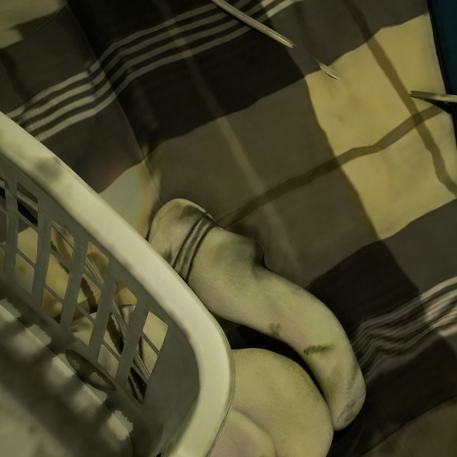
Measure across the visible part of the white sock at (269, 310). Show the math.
Actual size ~ 23.1 cm
Edges: (161, 206), (364, 401)
Size in the image = sqrt((364 - 161)**2 + (401 - 206)**2) = 281 px
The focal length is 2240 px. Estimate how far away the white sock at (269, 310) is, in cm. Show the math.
Depth = focal length * actual size / size in the image = 2240 * 23.1 / 281 = 184.1 cm
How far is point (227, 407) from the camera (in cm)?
158.2
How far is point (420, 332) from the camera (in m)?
1.818
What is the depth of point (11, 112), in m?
1.872
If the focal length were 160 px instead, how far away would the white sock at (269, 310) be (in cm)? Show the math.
Depth = focal length * actual size / size in the image = 160 * 23.1 / 281 = 13.2 cm
